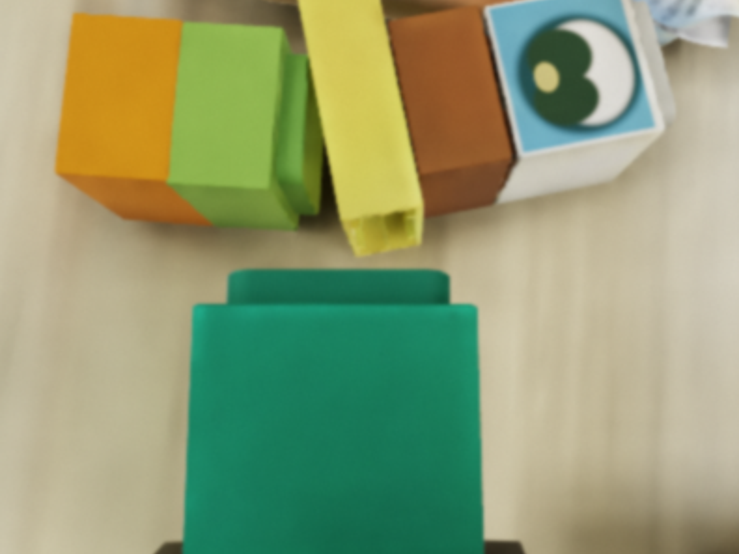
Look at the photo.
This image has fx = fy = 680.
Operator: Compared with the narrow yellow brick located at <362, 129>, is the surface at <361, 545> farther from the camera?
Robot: no
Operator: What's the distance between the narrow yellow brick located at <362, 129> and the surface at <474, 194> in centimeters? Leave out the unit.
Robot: 3
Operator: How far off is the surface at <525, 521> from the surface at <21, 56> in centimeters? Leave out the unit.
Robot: 16
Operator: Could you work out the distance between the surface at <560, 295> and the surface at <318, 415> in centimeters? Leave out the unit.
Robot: 10
